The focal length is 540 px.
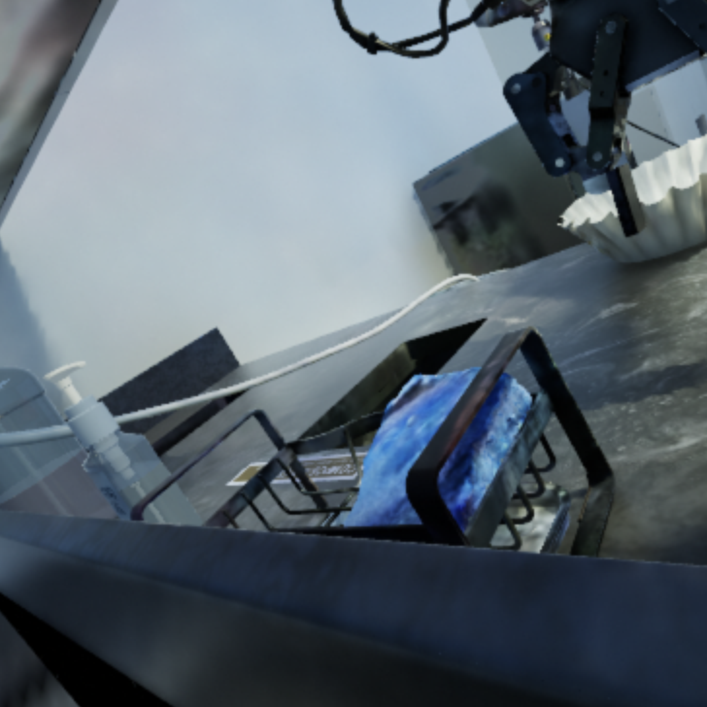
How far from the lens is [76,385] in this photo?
100.7 cm

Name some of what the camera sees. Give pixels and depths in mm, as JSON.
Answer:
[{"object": "clear pump bottle", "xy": [125, 469], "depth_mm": 365}, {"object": "black wire holder", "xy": [591, 453], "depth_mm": 243}]

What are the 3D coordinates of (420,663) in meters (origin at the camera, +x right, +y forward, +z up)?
(0.011, 0.091, -0.053)

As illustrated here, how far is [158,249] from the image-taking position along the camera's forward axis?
1.178 m

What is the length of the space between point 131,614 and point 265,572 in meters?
0.125

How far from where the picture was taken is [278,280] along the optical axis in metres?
1.389

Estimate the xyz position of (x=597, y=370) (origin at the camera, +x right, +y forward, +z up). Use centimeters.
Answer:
(15.9, 35.5, -1.1)

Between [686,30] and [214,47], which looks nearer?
[686,30]

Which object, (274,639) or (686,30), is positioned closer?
(274,639)

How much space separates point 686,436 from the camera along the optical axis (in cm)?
25.3

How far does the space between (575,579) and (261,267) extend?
1.331 metres

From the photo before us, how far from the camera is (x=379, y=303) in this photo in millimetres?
1634

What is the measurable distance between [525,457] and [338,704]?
11.9cm

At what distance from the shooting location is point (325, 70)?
5.507 ft

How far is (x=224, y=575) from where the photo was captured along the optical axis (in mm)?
141

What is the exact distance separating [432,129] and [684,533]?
2.035m

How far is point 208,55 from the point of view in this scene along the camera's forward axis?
1.383 metres
